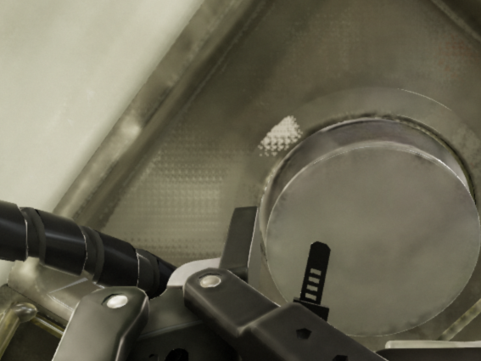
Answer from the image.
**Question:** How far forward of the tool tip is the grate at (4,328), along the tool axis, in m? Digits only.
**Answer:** 0.02

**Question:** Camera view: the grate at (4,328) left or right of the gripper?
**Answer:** left

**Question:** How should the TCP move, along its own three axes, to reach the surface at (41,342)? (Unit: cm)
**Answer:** 16 left, 10 down, 6 forward

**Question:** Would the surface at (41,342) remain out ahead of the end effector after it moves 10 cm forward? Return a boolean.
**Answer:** False

